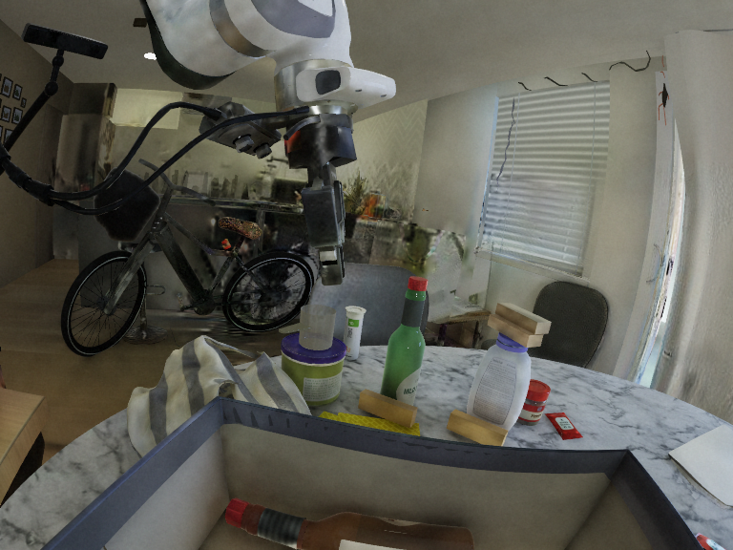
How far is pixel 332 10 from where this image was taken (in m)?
0.268

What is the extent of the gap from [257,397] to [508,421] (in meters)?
0.295

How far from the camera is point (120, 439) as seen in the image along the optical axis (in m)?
0.278

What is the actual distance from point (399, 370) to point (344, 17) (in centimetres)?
41.9

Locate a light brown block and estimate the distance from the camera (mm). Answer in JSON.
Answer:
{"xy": [520, 319], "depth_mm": 378}

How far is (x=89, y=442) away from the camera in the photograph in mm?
255

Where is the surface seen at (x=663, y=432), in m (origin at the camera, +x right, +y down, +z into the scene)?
(0.478, 0.252, 0.382)

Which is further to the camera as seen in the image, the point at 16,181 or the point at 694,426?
the point at 694,426

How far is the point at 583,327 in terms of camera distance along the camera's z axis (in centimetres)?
145.6

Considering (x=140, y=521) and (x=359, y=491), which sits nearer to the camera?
(x=140, y=521)

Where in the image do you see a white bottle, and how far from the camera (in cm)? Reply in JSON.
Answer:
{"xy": [504, 369], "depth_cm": 38.1}

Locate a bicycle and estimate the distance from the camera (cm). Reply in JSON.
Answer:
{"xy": [139, 206], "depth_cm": 138.4}

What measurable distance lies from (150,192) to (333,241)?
4.958 feet

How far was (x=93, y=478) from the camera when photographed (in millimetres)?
214

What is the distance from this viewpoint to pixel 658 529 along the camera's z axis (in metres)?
0.121

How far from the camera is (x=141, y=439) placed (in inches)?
10.04

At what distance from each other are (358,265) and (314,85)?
36.01 inches

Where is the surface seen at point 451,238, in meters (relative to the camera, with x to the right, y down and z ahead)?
(0.446, -0.192, 1.792)

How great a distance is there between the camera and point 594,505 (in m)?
0.195

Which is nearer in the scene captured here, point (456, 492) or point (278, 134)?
point (456, 492)
